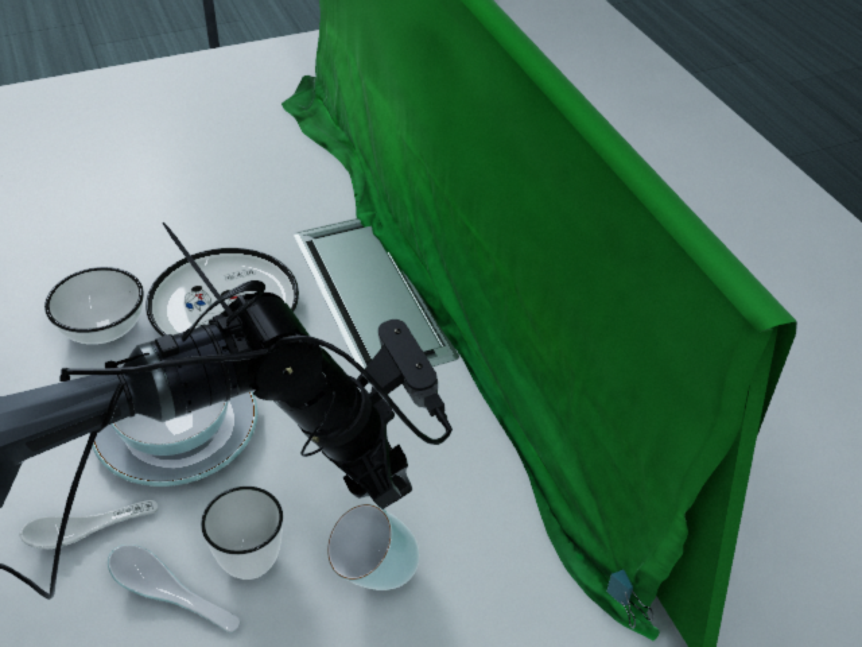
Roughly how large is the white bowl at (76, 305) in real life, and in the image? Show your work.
Actual size ≈ 11.4 cm
Edge pixels: (44, 305), (142, 305)
Size in the image = 142 − 44 = 98 px
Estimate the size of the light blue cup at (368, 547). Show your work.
Actual size ≈ 8.8 cm
Edge pixels: (334, 526), (413, 574)
Size in the image = √((413 − 334)² + (574 − 526)²) = 92 px
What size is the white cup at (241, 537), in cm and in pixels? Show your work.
Actual size ≈ 8.6 cm
Edge pixels: (241, 486), (241, 578)
Size in the image = 578 − 486 = 92 px
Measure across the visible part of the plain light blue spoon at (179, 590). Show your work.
Actual size ≈ 14.2 cm
Edge pixels: (109, 555), (239, 620)
Size in the image = √((239 − 109)² + (620 − 555)²) = 145 px
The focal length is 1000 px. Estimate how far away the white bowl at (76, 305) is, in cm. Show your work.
Depth = focal length × actual size ÷ size in the image = 1000 × 11.4 ÷ 98 = 116.3 cm
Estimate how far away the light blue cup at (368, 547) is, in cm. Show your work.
Depth = focal length × actual size ÷ size in the image = 1000 × 8.8 ÷ 92 = 95.7 cm
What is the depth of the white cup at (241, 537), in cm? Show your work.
Depth = focal length × actual size ÷ size in the image = 1000 × 8.6 ÷ 92 = 93.5 cm
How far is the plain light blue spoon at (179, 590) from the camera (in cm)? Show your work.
Depth = focal length × actual size ÷ size in the image = 1000 × 14.2 ÷ 145 = 97.9 cm
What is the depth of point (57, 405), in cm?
66.6
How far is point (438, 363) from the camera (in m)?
1.19
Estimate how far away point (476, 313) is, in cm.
114.0
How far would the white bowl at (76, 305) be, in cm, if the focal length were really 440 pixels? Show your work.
Depth = focal length × actual size ÷ size in the image = 440 × 11.4 ÷ 98 = 51.2 cm
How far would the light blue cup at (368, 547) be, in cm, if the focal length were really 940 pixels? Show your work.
Depth = focal length × actual size ÷ size in the image = 940 × 8.8 ÷ 92 = 89.9 cm
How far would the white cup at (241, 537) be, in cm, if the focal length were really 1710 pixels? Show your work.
Depth = focal length × actual size ÷ size in the image = 1710 × 8.6 ÷ 92 = 159.8 cm
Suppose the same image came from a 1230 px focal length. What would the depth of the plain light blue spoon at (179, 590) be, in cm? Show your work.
Depth = focal length × actual size ÷ size in the image = 1230 × 14.2 ÷ 145 = 120.5 cm
